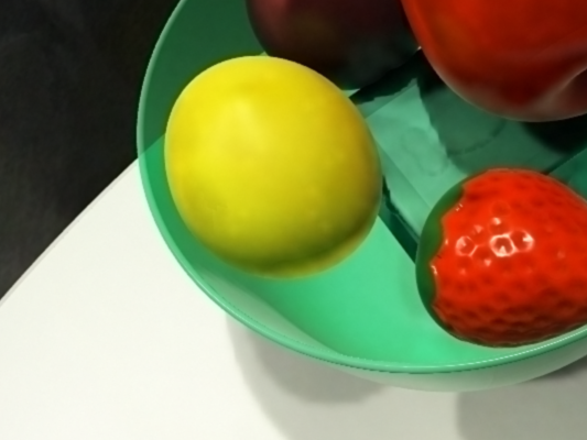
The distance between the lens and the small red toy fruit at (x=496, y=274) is 0.188 m.
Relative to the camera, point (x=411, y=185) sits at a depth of 0.242 m.
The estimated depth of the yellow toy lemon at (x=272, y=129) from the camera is 0.207 m.
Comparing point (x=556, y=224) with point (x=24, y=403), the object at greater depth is point (x=24, y=403).
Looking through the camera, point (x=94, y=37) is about 1.411 m away.
